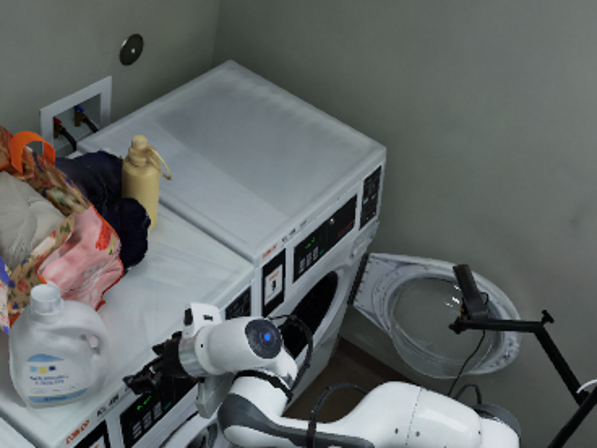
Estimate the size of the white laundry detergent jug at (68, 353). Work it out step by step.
True span: about 19.2 cm
Edge pixels: (9, 353), (108, 353)
Span in pixels = 108 - 9 = 99 px
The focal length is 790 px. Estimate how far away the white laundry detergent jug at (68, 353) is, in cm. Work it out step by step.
Depth = focal length * true span / span in pixels = 790 * 19.2 / 99 = 153.2 cm
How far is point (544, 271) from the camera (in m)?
2.525
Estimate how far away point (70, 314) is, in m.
1.488
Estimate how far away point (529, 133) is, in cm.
231.0
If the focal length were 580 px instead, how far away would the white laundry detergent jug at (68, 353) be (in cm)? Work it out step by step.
Depth = focal length * true span / span in pixels = 580 * 19.2 / 99 = 112.5 cm
